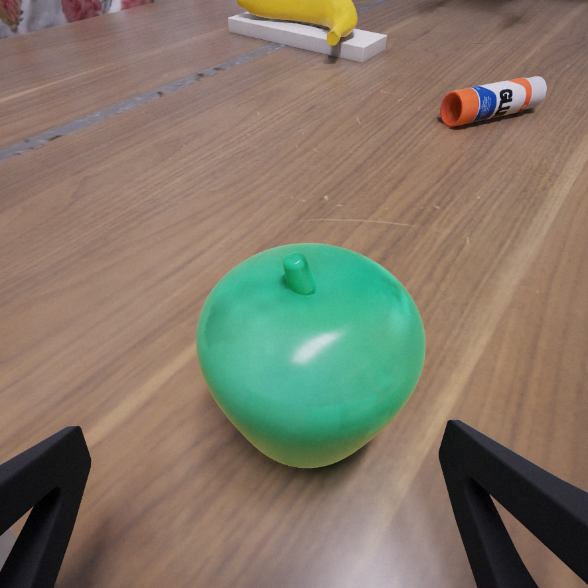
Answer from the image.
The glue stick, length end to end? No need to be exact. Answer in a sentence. A ruler laid along the glue stick would read about 10 centimeters.
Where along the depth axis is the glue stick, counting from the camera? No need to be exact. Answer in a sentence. The camera's distance to the glue stick comes out to 33 centimeters.
